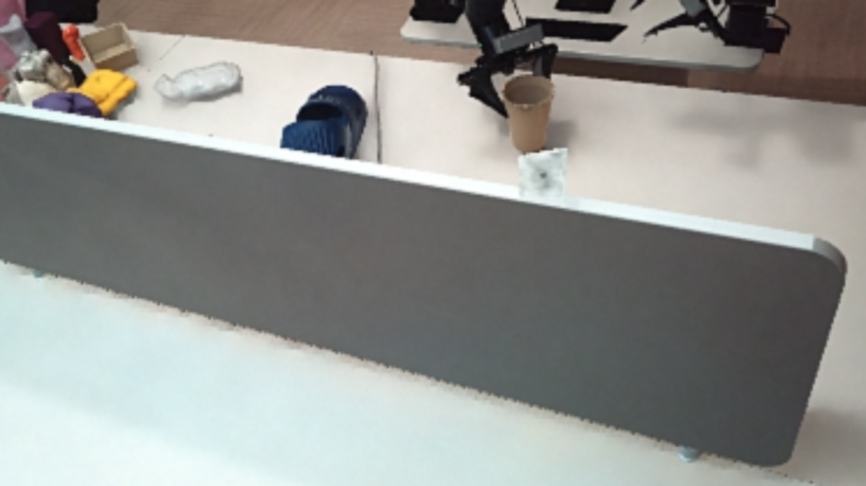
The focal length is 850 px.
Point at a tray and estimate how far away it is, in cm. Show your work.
Location: (116, 42)
Edge pixels: (86, 60), (133, 40)
Span in the image = √((133 − 86)² + (60 − 40)²) = 51 px
True span ≈ 11.0 cm
Distance = focal length × true span / span in the image = 850 × 11.0 / 51 = 183.3 cm
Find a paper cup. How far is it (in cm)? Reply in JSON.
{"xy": [531, 114], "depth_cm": 130.8}
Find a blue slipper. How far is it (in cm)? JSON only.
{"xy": [348, 98], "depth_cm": 150.4}
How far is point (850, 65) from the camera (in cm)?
260.3
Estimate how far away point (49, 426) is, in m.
1.15
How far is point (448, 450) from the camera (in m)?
1.02
